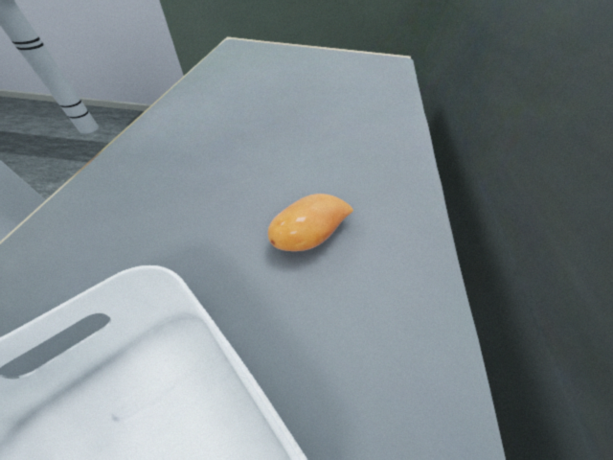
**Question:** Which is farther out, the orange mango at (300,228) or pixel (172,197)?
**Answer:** pixel (172,197)

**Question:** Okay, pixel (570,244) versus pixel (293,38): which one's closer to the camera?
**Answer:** pixel (570,244)

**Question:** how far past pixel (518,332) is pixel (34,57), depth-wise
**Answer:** 17.0 centimeters

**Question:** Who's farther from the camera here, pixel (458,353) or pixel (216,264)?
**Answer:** pixel (216,264)

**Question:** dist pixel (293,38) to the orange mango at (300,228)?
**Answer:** 113.1 centimeters

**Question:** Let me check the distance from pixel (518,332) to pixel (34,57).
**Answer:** 130.3 centimeters

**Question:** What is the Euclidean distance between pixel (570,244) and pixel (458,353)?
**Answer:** 31.2 centimeters

